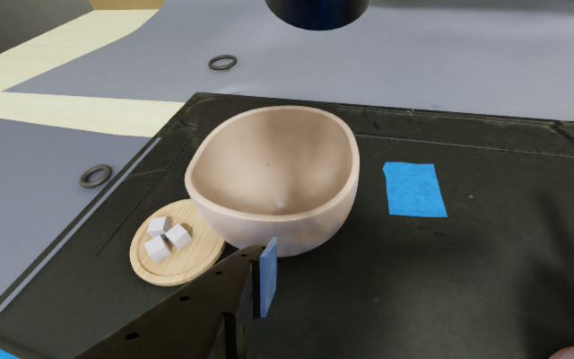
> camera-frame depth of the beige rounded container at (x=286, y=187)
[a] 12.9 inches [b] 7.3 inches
[b] 7.3 inches
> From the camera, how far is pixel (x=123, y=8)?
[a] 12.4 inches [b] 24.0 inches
[b] 24.0 inches
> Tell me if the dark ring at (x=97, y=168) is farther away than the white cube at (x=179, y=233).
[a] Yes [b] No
[a] Yes
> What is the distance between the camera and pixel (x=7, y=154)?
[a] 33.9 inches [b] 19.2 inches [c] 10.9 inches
[c] 10.9 inches
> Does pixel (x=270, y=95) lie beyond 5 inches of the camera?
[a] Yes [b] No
[a] Yes
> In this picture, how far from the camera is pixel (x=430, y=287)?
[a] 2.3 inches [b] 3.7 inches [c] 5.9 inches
[c] 5.9 inches
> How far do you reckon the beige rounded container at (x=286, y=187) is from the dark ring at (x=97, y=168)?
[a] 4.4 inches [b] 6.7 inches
[b] 6.7 inches
